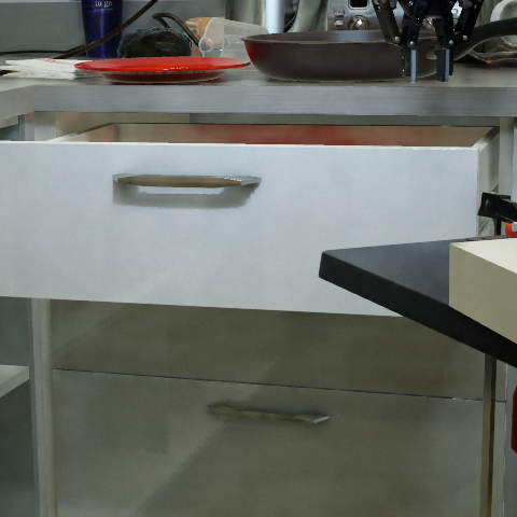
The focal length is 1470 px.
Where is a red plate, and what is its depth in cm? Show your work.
Position in the image: (165, 69)
Edges: (79, 70), (228, 70)
Apparent size = 228 - 79 = 149 px
Physical size: about 21.0 cm
Depth = focal length * physical size / apparent size = 1470 * 21.0 / 149 = 207.2 cm
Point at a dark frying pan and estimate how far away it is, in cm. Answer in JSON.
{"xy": [362, 45], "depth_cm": 197.6}
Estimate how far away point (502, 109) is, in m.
1.899
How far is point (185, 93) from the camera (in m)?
2.032
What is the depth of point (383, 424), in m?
2.064
